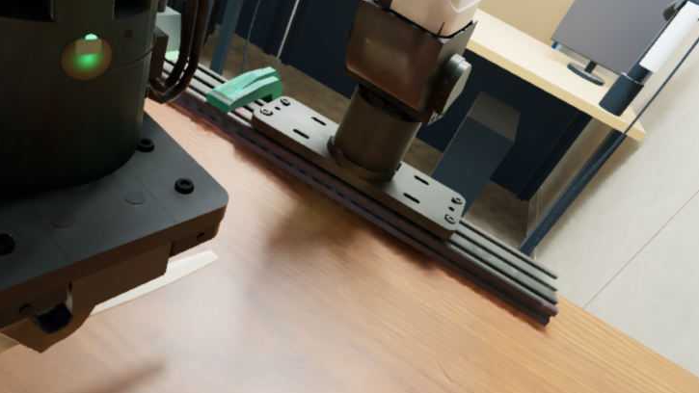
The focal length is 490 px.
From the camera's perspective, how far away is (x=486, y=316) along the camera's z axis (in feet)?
1.28

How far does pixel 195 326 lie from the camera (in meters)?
0.28

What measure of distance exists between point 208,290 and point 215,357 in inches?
1.85

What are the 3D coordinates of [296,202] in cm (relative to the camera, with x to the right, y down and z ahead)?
(-4.4, 0.5, 40.7)

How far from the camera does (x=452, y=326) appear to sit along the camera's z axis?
1.194 ft

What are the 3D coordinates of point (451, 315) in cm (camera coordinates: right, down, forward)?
(7.7, 9.0, 37.3)

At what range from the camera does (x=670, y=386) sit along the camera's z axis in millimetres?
415

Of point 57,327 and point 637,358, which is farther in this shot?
point 637,358

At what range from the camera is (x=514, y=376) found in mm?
348

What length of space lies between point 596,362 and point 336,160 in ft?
0.88

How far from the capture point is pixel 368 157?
1.318ft

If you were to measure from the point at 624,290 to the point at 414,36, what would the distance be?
105.8cm

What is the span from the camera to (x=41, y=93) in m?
0.10

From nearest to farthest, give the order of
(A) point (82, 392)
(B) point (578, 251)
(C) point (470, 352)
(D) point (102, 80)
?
(D) point (102, 80), (A) point (82, 392), (C) point (470, 352), (B) point (578, 251)

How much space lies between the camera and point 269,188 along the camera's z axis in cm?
40.7

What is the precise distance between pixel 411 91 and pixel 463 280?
0.17 m

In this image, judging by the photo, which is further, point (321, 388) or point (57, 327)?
point (321, 388)

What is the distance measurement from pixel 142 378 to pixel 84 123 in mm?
169

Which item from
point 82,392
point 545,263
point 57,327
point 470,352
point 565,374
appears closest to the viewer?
point 57,327

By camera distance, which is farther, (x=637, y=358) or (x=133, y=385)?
(x=637, y=358)

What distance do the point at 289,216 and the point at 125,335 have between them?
16.1 centimetres

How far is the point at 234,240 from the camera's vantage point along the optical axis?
34.3 centimetres

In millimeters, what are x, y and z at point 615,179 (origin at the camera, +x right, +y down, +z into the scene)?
(858, -55, 1581)
